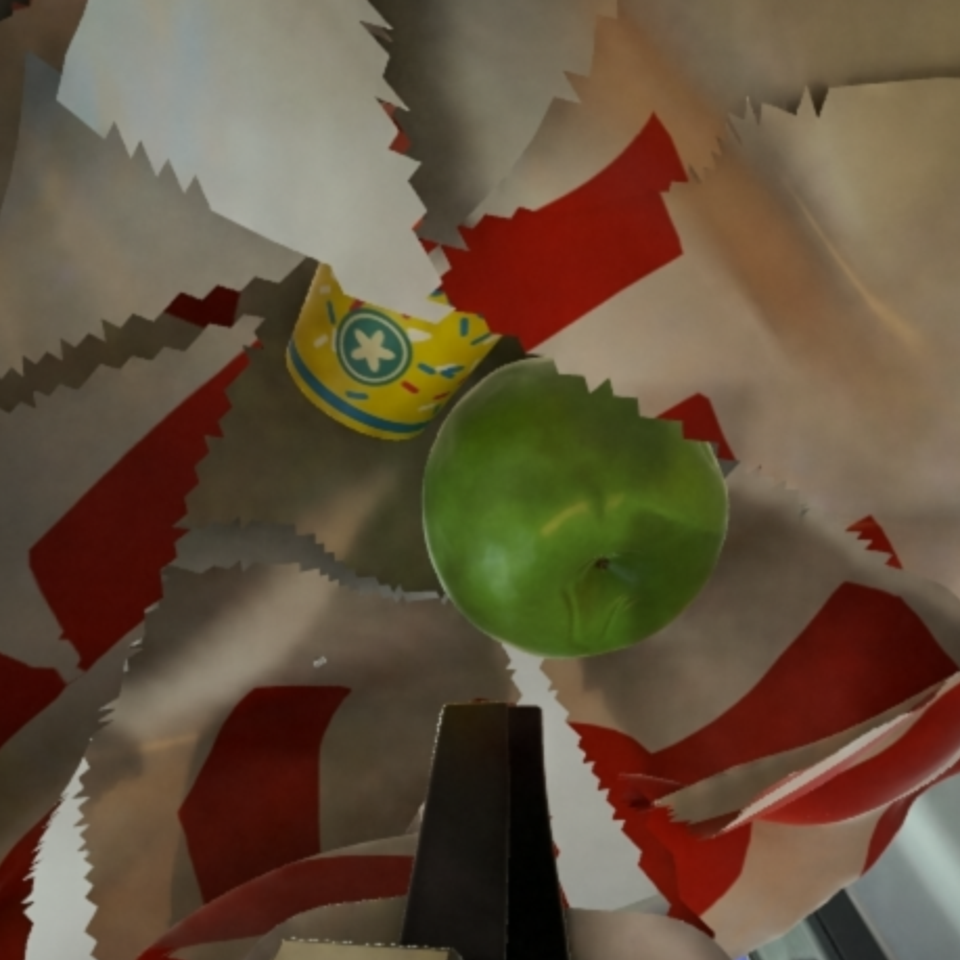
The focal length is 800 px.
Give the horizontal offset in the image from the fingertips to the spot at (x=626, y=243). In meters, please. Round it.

right 0.02 meters

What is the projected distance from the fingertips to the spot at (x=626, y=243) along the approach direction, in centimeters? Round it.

~5 centimeters

